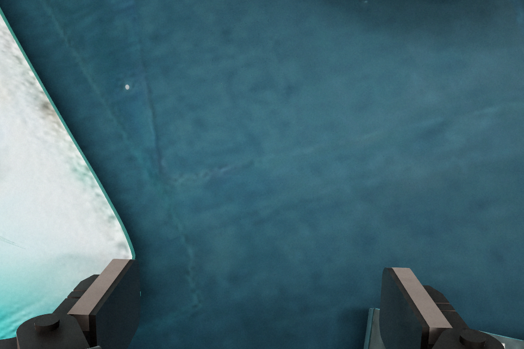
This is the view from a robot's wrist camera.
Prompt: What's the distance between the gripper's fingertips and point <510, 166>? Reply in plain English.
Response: The straight-line distance between the gripper tips and point <510, 166> is 126 mm.

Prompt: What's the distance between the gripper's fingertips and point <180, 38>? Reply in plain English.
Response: The straight-line distance between the gripper tips and point <180, 38> is 136 mm.

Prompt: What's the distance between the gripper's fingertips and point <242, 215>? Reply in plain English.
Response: The straight-line distance between the gripper tips and point <242, 215> is 67 mm.

